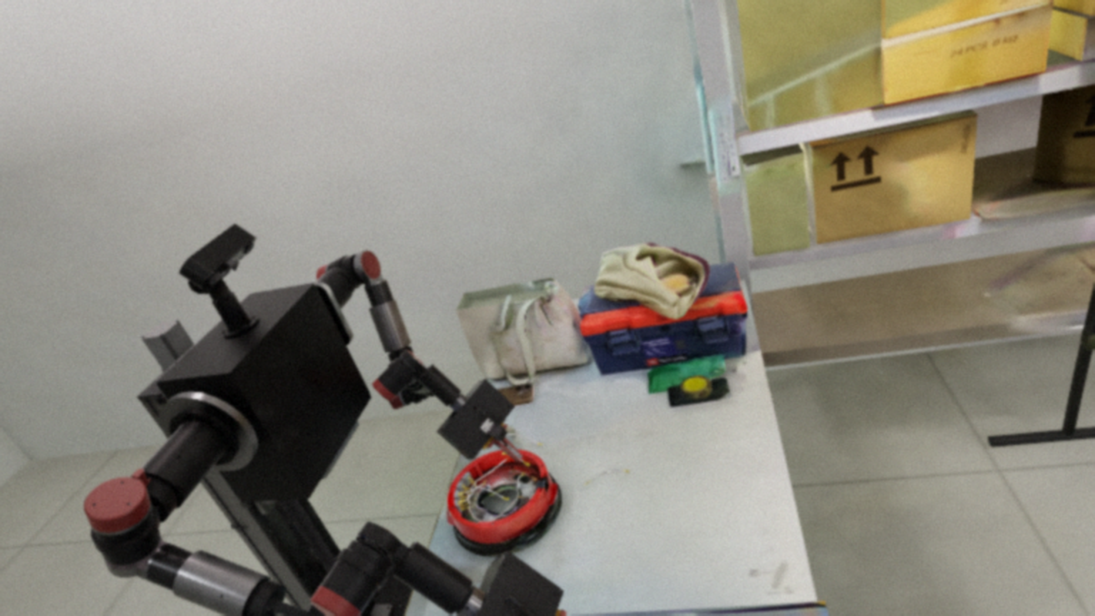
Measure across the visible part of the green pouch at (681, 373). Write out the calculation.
Physical size: about 18.8 cm
Edge pixels: (648, 382), (723, 362)
Apparent size = sqrt((723 - 648)^2 + (382 - 362)^2) = 78 px
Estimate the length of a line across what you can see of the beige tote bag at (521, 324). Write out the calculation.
Physical size: about 25.3 cm
Edge pixels: (509, 285), (537, 373)
Apparent size = sqrt((537 - 509)^2 + (373 - 285)^2) = 92 px
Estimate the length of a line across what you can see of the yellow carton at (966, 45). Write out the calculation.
Physical size: about 16.1 cm
Edge pixels: (961, 21), (975, 86)
Apparent size = sqrt((975 - 961)^2 + (86 - 21)^2) = 66 px
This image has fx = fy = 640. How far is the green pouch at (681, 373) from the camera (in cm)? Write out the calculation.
Depth = focal length * physical size / apparent size = 640 * 18.8 / 78 = 154.3 cm
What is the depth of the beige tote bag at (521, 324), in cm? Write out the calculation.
Depth = focal length * physical size / apparent size = 640 * 25.3 / 92 = 176.0 cm
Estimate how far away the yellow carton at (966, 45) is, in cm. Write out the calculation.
Depth = focal length * physical size / apparent size = 640 * 16.1 / 66 = 156.1 cm
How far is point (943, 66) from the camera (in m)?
1.539
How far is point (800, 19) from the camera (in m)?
1.544
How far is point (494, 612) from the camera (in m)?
0.727
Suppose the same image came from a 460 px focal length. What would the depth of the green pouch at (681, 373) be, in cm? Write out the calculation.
Depth = focal length * physical size / apparent size = 460 * 18.8 / 78 = 110.9 cm
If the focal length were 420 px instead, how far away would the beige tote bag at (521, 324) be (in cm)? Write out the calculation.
Depth = focal length * physical size / apparent size = 420 * 25.3 / 92 = 115.5 cm
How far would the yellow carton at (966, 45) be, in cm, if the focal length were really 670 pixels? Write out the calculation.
Depth = focal length * physical size / apparent size = 670 * 16.1 / 66 = 163.4 cm
